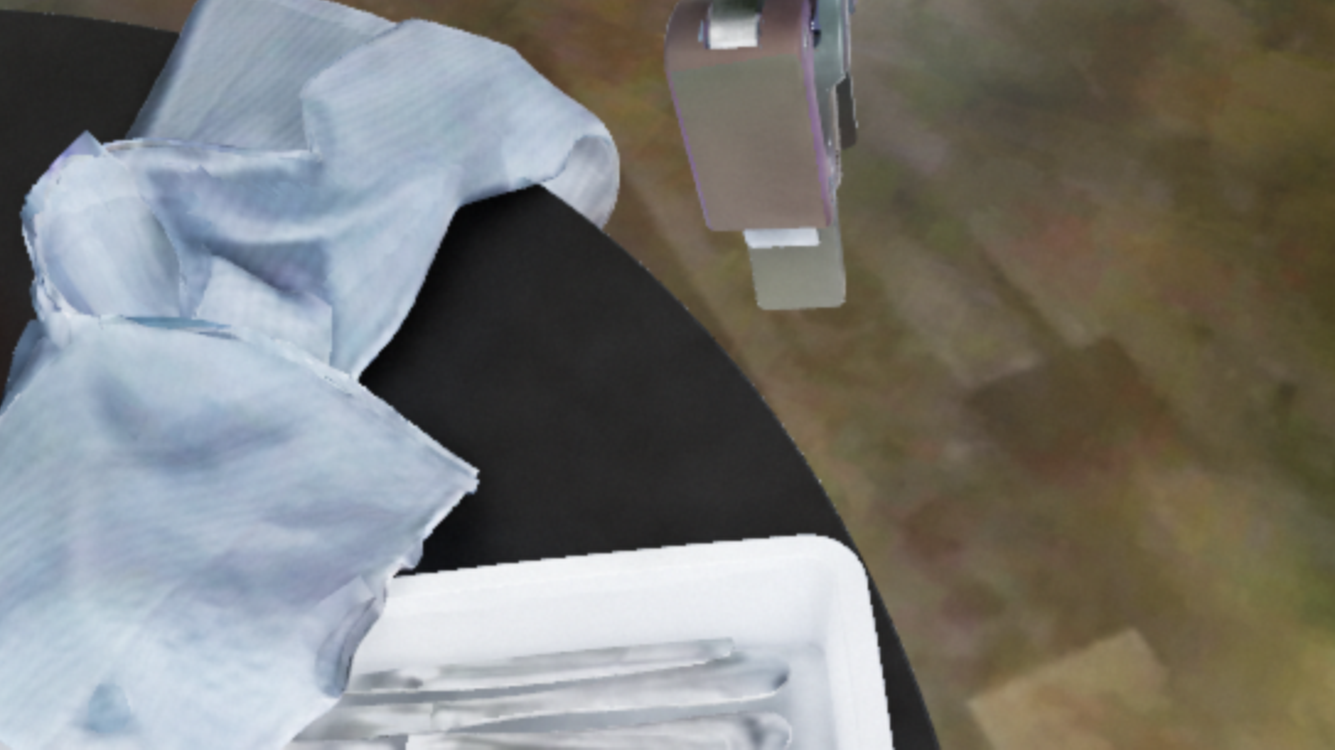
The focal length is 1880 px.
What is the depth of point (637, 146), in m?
1.900
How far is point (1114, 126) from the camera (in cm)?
185.3
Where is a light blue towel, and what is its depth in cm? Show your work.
Pixel: (220, 529)
Endpoints: (32, 285), (462, 497)
Size in the image = √((462 - 32)² + (497 - 285)²) = 479 px
Physical size ≈ 16.6 cm
Depth = focal length × physical size / size in the image = 1880 × 16.6 / 479 = 65.2 cm
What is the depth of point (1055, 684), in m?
1.431
